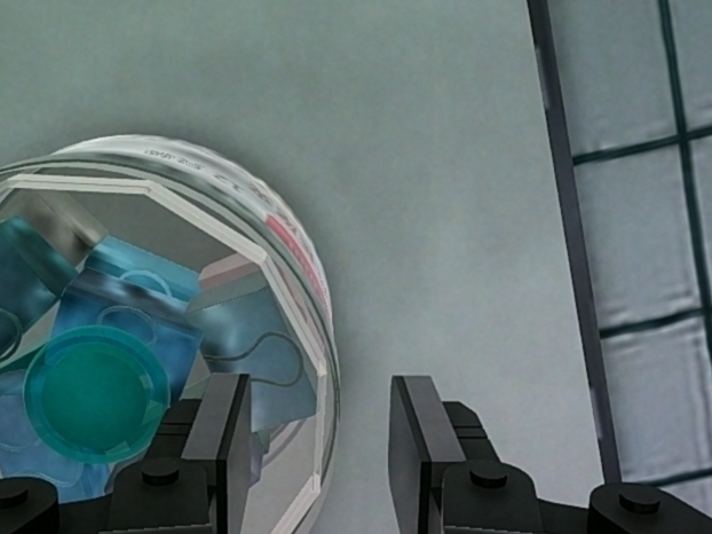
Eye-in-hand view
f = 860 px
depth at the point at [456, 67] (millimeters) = 207
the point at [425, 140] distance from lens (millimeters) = 211
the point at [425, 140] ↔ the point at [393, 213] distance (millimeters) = 20
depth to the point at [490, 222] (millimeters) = 217
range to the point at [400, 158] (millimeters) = 212
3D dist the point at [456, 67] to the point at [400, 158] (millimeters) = 26
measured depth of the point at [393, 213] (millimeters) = 215
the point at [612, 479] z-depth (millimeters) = 236
